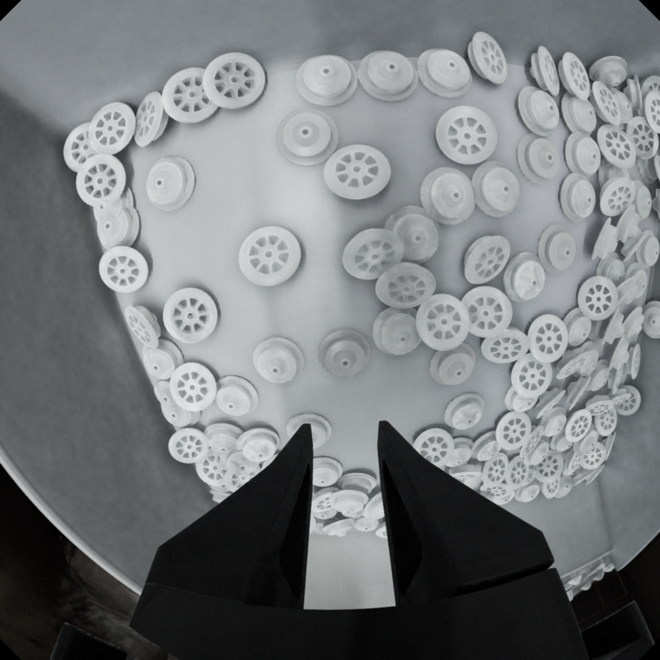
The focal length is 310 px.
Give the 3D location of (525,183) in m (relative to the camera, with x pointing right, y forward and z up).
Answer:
(0.100, 0.126, 0.076)

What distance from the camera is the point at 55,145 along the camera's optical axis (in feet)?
0.323

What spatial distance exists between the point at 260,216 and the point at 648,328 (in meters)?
0.274

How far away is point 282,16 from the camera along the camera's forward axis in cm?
8.0

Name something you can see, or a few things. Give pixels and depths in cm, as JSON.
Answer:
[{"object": "white plastic wheel", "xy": [348, 348], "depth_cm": 15.6}, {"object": "loose wheel", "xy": [489, 315], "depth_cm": 14.3}]

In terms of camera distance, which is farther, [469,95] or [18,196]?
[469,95]

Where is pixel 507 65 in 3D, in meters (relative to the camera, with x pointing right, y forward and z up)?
(0.091, 0.100, 0.136)

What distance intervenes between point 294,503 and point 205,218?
0.129m

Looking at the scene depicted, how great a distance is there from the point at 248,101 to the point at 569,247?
0.174 m

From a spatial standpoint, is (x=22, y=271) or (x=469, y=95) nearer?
(x=22, y=271)

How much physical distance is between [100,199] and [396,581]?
204 mm

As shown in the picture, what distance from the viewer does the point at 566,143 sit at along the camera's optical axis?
0.111m

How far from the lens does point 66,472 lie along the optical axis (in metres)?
0.094

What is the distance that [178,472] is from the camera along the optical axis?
0.618 feet

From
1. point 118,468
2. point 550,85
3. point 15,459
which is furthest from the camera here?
point 118,468

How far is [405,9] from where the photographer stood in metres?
0.079

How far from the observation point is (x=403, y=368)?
0.170 m

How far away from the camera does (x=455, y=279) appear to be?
14.9 cm
